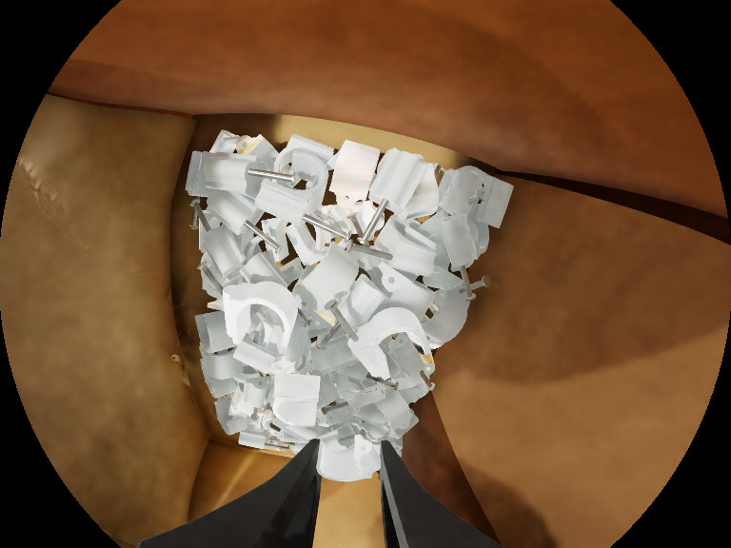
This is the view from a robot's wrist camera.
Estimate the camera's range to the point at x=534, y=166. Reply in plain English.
Roughly 0.063 meters.

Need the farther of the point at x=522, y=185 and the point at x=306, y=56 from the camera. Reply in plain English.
That would be the point at x=522, y=185.

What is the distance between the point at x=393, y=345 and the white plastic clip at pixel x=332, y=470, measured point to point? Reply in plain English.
Straight line: 0.056 meters.

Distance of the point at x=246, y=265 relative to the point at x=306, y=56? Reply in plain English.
The distance is about 0.067 meters.

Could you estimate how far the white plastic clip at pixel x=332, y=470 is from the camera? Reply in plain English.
Roughly 0.076 meters from the viewpoint.

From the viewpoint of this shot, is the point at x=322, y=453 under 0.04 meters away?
no

